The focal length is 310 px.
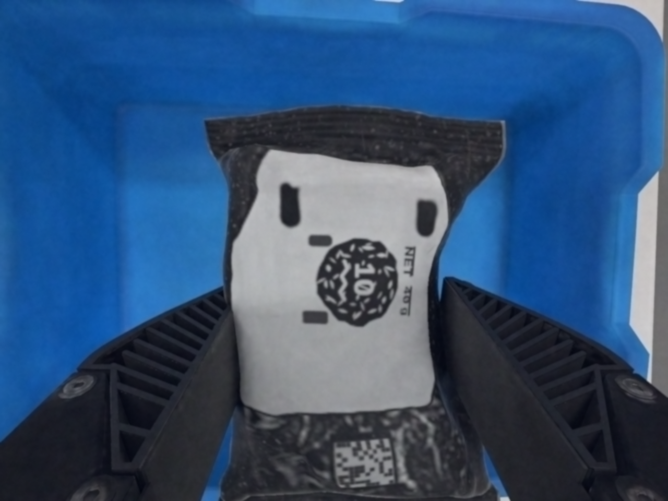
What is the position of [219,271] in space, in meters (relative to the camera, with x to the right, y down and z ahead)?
(-0.078, 0.014, 0.215)

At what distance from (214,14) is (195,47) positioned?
25 mm

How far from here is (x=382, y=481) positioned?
80 mm

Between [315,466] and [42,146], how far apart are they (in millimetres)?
197

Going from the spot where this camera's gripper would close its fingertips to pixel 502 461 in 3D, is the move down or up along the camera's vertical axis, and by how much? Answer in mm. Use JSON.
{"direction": "down", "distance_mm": 27}

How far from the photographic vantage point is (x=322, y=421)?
0.079 meters

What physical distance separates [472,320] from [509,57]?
6.19 inches

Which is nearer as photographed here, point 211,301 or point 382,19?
point 211,301

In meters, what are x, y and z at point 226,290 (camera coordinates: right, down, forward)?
(-0.028, 0.011, 0.083)

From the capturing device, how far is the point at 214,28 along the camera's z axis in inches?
5.83

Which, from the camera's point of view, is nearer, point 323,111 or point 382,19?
point 323,111

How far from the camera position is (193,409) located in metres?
0.060

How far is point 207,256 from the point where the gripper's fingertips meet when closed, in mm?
138

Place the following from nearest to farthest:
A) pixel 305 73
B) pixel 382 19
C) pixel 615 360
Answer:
pixel 615 360 < pixel 382 19 < pixel 305 73

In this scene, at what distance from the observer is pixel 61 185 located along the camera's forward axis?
0.168 m

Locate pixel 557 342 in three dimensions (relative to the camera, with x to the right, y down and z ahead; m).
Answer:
(0.054, 0.022, 0.075)

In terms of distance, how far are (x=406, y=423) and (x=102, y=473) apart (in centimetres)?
6.4

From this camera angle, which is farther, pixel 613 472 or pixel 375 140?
pixel 375 140

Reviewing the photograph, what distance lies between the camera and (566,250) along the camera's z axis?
182 millimetres

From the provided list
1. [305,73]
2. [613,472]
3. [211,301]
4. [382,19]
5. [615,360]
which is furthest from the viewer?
[305,73]

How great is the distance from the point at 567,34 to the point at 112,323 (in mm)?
301

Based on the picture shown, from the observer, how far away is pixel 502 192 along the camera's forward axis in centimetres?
22.4

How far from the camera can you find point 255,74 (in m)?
0.178

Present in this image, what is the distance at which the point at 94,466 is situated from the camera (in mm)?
44

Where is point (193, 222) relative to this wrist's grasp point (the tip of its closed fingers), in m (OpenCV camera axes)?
(-0.099, -0.037, 0.101)

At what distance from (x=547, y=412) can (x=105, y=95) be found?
10.02 inches

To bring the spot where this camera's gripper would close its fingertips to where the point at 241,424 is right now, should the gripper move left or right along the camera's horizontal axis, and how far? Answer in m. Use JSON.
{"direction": "left", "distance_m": 0.029}
